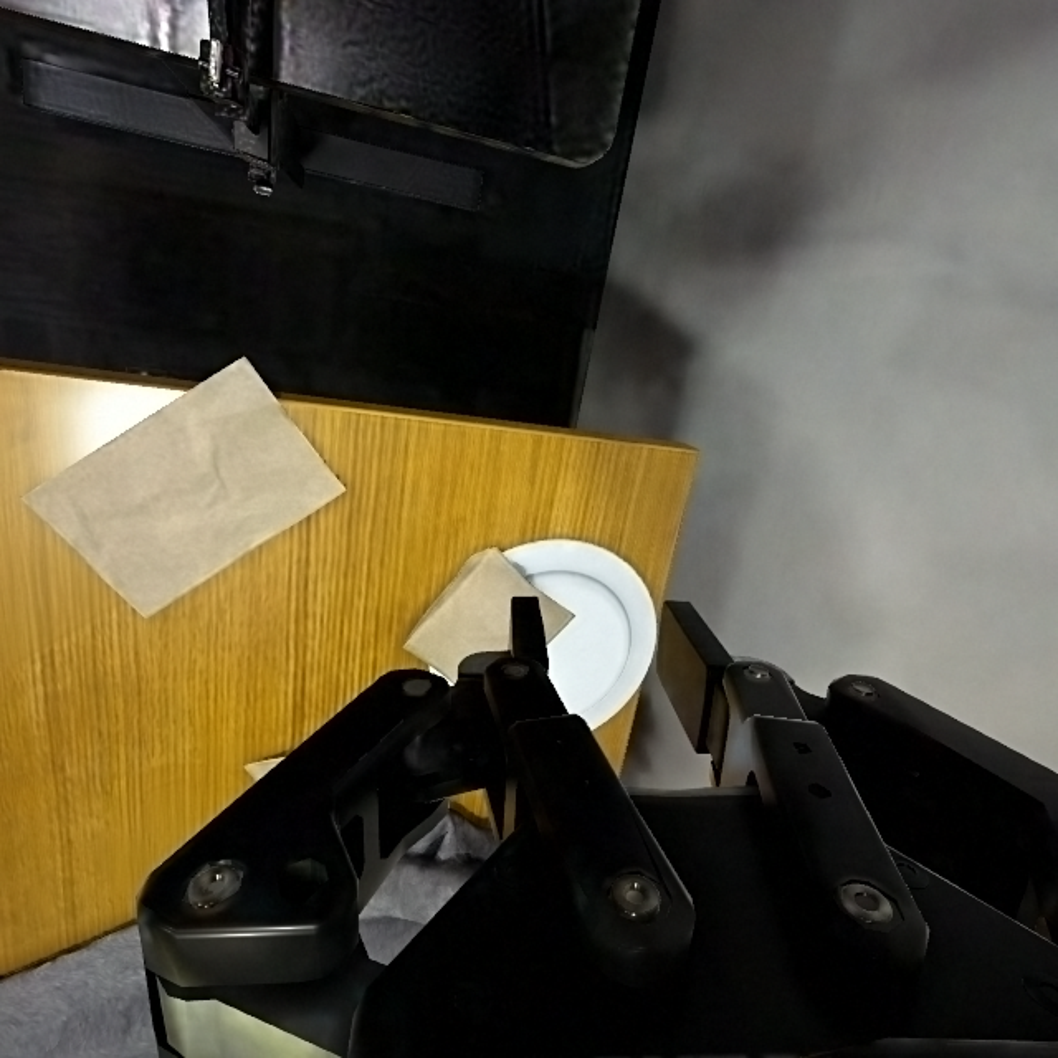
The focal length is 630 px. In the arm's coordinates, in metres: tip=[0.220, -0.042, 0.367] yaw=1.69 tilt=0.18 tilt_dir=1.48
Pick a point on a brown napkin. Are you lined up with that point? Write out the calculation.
Brown napkin: at (195, 480)
Spot straight below the gripper: (458, 425)
Offset right in the picture ≈ -0.168 m
Offset up in the picture ≈ -0.035 m
Picture right, in the arm's axes = (cos(yaw), sin(yaw)) = (cos(1.69), sin(1.69)) = (-0.119, 0.993)
Picture up, in the arm's axes = (-sin(yaw), cos(yaw)) = (-0.993, -0.119)
Move = offset right × picture right + offset up × picture up = -0.168 × (-0.119, 0.993) + (-0.035) × (-0.993, -0.119) = (0.055, -0.163) m
Goal = tip + move = (0.220, -0.042) + (0.055, -0.163) = (0.275, -0.205) m
Distance to move = √(0.055² + (-0.163)²) = 0.172 m
Lined up (within 0.02 m)? 0.172 ≥ 0.02, so no
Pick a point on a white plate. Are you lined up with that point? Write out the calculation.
White plate: at (625, 622)
Spot straight below the gripper: (458, 425)
Offset right in the picture ≈ 0.135 m
Offset up in the picture ≈ -0.156 m
Picture right, in the arm's axes = (cos(yaw), sin(yaw)) = (cos(1.69), sin(1.69)) = (-0.119, 0.993)
Picture up, in the arm's axes = (-sin(yaw), cos(yaw)) = (-0.993, -0.119)
Move = offset right × picture right + offset up × picture up = 0.135 × (-0.119, 0.993) + (-0.156) × (-0.993, -0.119) = (0.139, 0.153) m
Goal = tip + move = (0.220, -0.042) + (0.139, 0.153) = (0.359, 0.111) m
Distance to move = √(0.139² + 0.153²) = 0.207 m
Lined up (within 0.02 m)? 0.207 ≥ 0.02, so no
